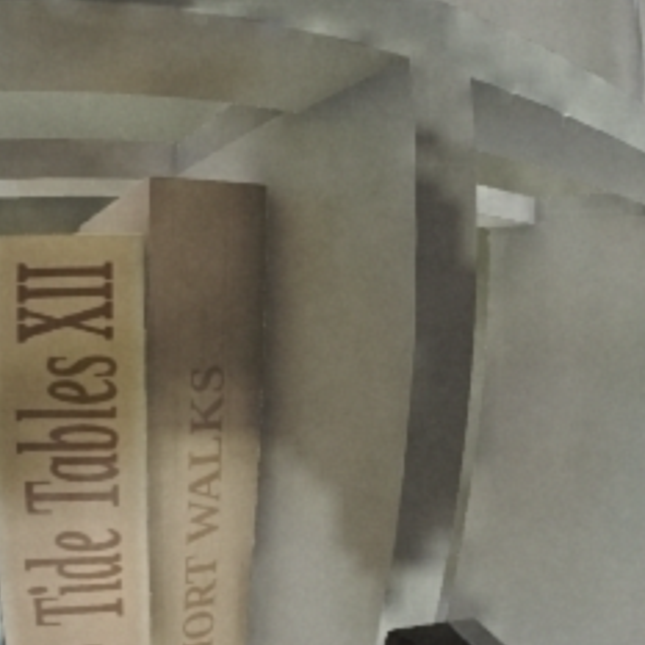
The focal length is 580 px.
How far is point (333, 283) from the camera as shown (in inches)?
4.97

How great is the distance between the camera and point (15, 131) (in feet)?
0.773

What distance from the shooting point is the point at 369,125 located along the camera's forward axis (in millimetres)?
113

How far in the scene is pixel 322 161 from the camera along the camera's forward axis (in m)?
0.129

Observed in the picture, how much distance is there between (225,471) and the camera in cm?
15.1

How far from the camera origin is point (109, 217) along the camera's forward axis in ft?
0.592

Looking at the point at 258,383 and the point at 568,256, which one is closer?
the point at 258,383

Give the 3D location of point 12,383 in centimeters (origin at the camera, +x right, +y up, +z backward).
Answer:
(-7.1, -1.3, -11.9)

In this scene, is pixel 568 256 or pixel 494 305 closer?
pixel 568 256

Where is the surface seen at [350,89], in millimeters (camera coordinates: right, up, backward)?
(8, 50, -118)

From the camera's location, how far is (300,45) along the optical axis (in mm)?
96

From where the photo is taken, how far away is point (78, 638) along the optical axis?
0.122m

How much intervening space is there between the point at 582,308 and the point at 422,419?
0.244 meters

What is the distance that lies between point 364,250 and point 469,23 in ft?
0.180

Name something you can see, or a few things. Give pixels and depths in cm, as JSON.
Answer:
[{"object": "tan book", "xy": [51, 571], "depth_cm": 12.0}, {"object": "thick book", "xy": [195, 643], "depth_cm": 15.0}]

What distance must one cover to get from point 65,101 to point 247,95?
0.172 m

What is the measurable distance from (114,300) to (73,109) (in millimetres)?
167
